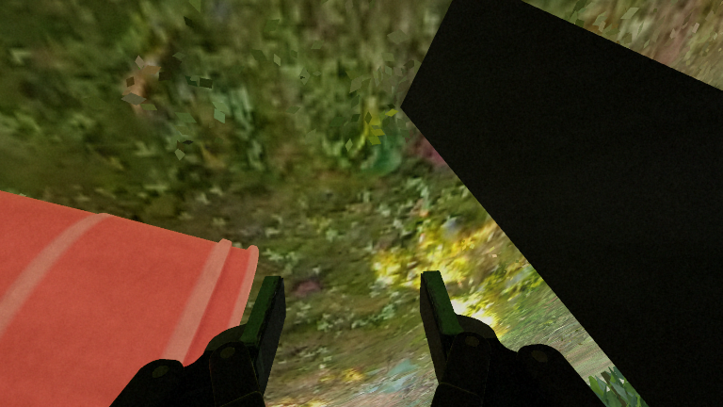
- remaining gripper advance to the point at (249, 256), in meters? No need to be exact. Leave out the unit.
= 0.20
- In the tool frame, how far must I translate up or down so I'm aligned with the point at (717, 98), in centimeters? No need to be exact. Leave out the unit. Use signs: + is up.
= 8
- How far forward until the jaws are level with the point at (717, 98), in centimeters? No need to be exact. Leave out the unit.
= 3
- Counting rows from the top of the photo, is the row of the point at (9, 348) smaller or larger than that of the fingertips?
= Larger
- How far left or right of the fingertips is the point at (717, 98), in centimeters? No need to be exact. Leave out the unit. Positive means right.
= 18
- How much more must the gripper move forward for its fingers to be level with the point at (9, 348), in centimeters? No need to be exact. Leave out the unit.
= 6
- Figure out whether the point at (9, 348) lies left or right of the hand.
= left
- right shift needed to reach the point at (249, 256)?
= Nope
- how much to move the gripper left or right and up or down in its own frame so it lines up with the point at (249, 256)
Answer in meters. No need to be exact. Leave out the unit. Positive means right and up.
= [-0.12, -0.11]
